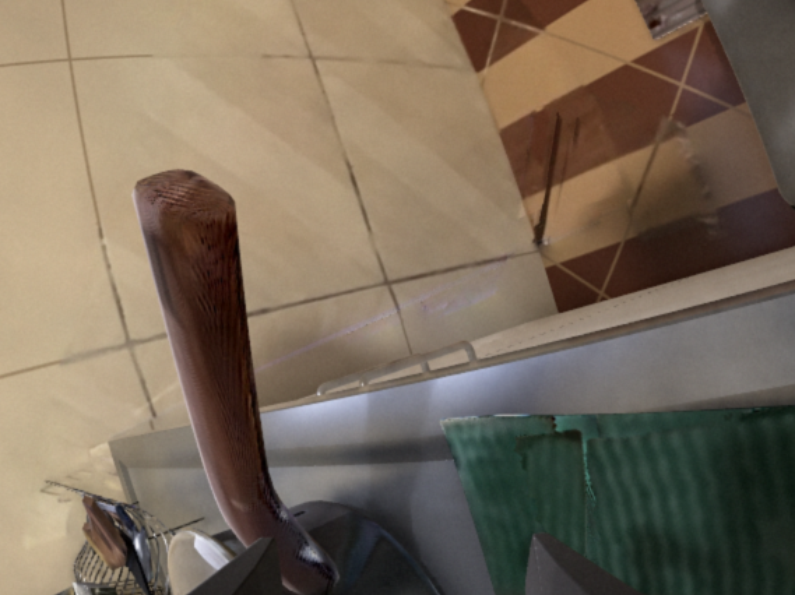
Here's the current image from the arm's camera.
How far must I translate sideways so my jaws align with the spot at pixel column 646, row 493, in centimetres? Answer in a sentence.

Measured sideways from the fingers, the position of the spot at pixel column 646, row 493 is 8 centimetres to the right.

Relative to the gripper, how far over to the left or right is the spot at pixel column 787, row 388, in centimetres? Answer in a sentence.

Centering the tool tip on the spot at pixel column 787, row 388 calls for a sideways translation of 10 centimetres to the right.

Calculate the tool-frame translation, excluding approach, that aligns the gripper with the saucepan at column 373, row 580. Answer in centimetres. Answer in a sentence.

Move the gripper 1 centimetre to the left and 12 centimetres down.

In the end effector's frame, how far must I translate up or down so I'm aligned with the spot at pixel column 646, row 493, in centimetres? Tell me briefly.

Shift 3 centimetres down.

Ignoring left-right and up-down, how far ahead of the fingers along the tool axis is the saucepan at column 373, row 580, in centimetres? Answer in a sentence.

The fingertips would draw level with the saucepan at column 373, row 580 after a forward move of 13 centimetres.

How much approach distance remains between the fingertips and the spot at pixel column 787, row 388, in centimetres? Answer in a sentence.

To be level with the spot at pixel column 787, row 388, the gripper must still advance 4 centimetres.

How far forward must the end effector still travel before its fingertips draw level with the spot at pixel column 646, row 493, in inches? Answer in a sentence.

The approach-axis offset between the TCP and the spot at pixel column 646, row 493 is 3 inches.

